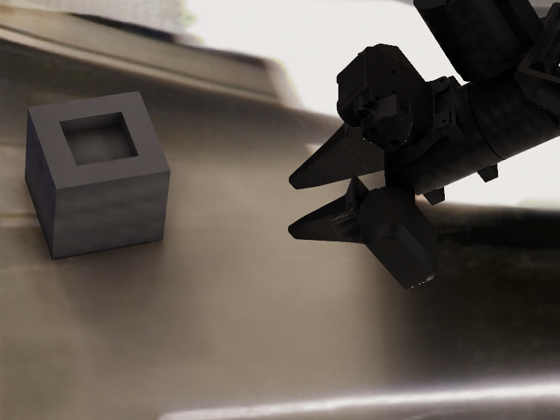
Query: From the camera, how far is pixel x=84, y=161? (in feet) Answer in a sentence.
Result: From where the picture was taken, pixel x=84, y=161 is about 5.6 feet away.
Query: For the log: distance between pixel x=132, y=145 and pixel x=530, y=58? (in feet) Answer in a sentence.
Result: Between pixel x=132, y=145 and pixel x=530, y=58, the distance is 1.4 feet.
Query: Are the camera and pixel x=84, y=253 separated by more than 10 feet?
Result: no
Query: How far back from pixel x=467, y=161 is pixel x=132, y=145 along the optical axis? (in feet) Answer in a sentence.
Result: Pixel x=132, y=145 is more remote from the camera than pixel x=467, y=161 by 0.8 feet.
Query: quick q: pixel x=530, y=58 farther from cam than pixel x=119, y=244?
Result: no
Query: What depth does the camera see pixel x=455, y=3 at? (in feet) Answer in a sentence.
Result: The estimated depth of pixel x=455, y=3 from the camera is 4.6 feet.
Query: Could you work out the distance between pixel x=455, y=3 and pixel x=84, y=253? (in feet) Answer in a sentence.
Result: distance from pixel x=455, y=3 to pixel x=84, y=253 is roughly 1.5 feet
